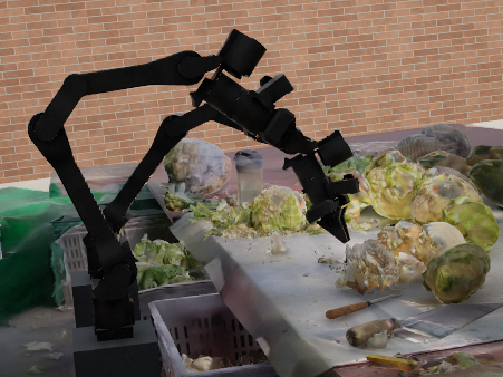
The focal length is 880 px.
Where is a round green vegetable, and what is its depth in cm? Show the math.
Position in the image: (466, 261)
Opposite edges: (431, 292), (486, 251)
Size in pixels = sqrt((486 - 431)^2 + (292 - 251)^2) = 69 px
True size ≈ 12.8 cm
Depth = focal length * true size / size in pixels = 880 * 12.8 / 69 = 163.2 cm
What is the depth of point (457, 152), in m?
2.679
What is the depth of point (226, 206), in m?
2.823
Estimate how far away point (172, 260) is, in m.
2.414
